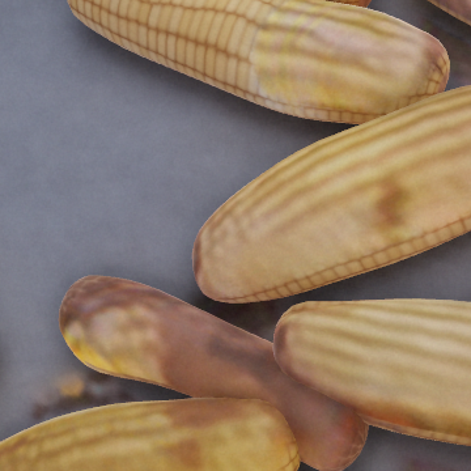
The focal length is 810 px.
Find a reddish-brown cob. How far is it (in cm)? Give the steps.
Location: (237, 363)
Endpoints: (62, 300), (366, 437)
Size in the image = √((366 − 62)² + (437 − 300)²) = 333 px
Physical size ≈ 13.0 cm
Depth = focal length × physical size ÷ size in the image = 810 × 13.0 ÷ 333 = 31.6 cm
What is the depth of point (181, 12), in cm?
32.9
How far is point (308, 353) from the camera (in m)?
0.292
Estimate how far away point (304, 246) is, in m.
0.298
